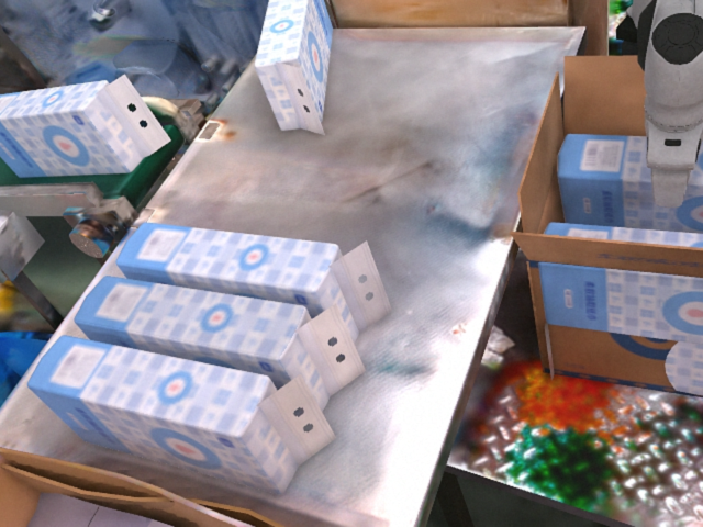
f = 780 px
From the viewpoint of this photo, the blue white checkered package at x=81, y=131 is 4.8 ft away.
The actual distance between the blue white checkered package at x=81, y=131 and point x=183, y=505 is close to 2.6 ft.
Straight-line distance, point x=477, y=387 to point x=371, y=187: 1.3 ft.
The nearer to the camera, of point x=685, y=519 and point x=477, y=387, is point x=685, y=519.
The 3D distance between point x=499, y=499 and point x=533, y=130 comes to 2.8 ft.
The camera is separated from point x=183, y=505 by 3.1 ft.
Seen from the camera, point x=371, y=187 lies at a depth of 4.5 ft.
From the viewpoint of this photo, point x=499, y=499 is 5.8 ft away.
